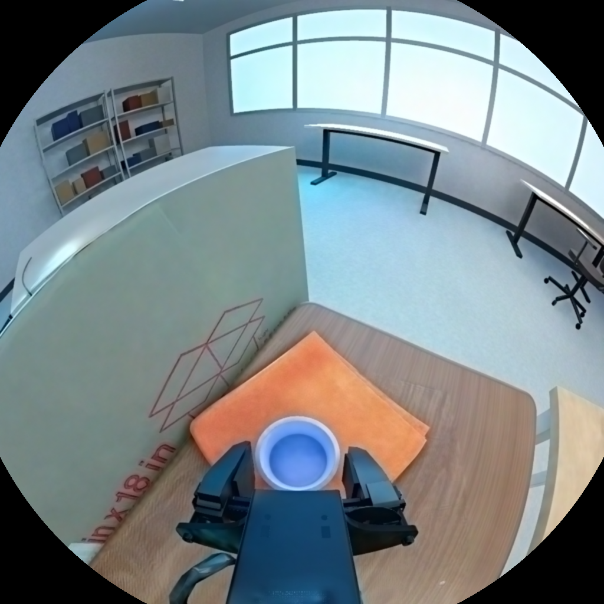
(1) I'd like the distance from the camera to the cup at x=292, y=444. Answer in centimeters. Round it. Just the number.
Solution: 16
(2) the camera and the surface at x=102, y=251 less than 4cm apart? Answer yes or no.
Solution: No
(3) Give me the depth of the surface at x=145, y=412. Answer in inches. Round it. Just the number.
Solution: 5
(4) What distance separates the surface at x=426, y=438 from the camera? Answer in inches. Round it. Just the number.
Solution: 6
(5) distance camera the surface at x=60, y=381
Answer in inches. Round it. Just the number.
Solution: 3
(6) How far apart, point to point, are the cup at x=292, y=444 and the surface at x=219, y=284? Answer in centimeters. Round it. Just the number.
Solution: 13
